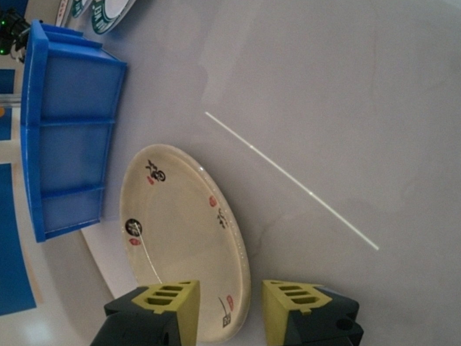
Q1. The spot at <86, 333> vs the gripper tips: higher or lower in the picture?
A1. lower

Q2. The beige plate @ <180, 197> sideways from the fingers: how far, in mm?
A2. 35 millimetres to the left

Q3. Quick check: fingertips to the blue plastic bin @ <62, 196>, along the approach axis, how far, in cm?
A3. approximately 11.4 centimetres

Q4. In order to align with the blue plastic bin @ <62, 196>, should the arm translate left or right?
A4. left

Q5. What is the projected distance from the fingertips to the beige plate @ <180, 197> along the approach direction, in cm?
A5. approximately 4.6 centimetres

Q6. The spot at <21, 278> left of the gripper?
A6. yes

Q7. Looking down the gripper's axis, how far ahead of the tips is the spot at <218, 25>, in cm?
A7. approximately 3.1 centimetres

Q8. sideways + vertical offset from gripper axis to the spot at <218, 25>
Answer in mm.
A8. 8 millimetres to the left and 160 millimetres up

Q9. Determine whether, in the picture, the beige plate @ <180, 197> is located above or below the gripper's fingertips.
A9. above

